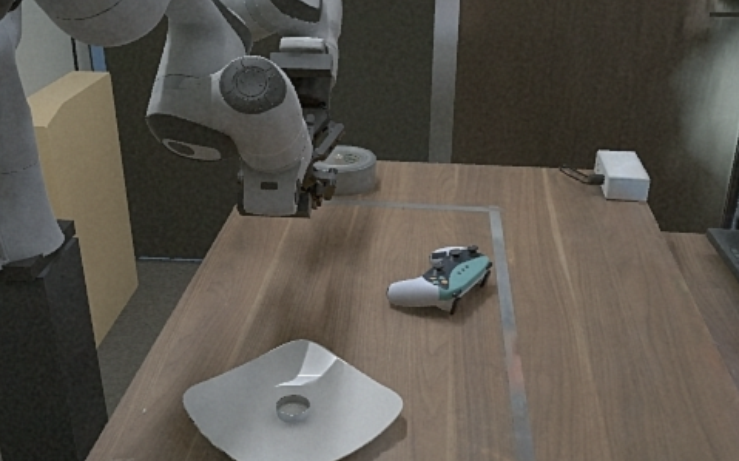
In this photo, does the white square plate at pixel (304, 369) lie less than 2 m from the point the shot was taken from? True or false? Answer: True
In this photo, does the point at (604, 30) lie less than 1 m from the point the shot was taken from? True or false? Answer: False
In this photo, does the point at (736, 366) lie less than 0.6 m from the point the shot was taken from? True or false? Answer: False
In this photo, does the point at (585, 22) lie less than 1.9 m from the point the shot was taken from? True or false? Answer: False
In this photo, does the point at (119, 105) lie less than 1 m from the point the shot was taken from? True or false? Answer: False
